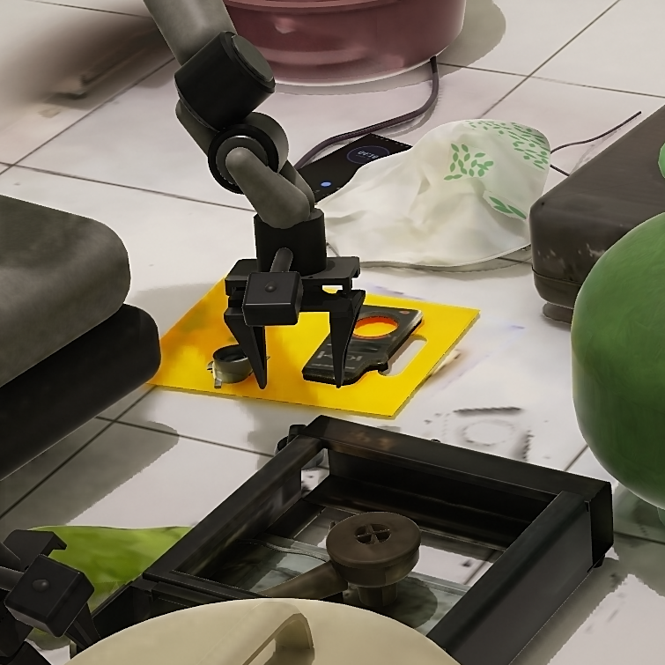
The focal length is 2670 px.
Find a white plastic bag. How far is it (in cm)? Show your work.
Pixel: (387, 215)
Endpoints: (432, 129), (432, 265)
Size in pixels = 265 − 129 = 136 px
Physical size ≈ 12.9 cm
Depth = focal length × physical size ÷ size in pixels = 2670 × 12.9 ÷ 136 = 253.3 cm
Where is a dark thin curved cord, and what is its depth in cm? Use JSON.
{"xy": [345, 137], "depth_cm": 277.4}
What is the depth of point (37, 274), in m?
2.108
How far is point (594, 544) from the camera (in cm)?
205.1
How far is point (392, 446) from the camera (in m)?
2.084
